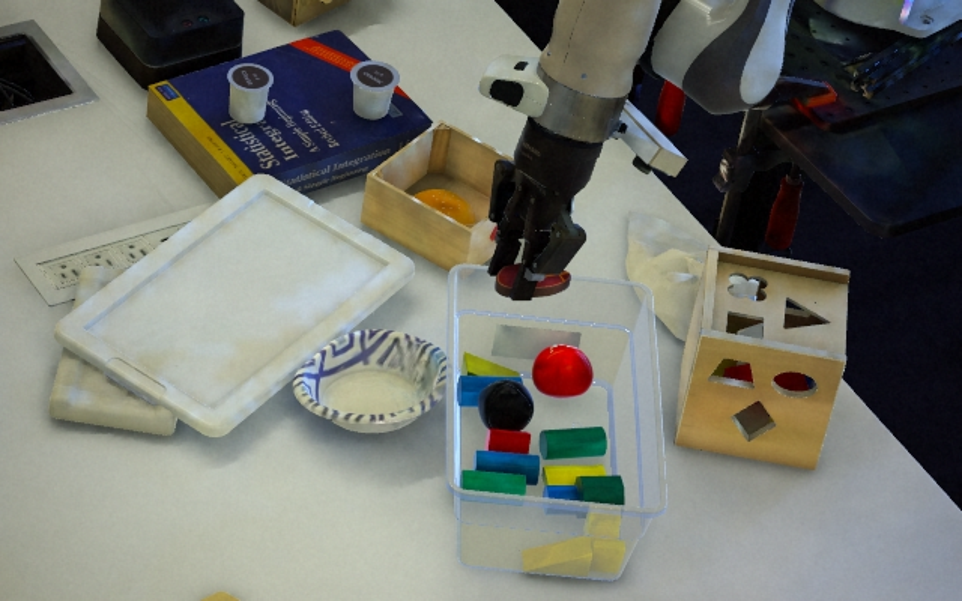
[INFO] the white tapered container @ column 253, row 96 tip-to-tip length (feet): 0.2
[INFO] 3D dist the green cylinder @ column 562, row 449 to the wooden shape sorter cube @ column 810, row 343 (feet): 0.8
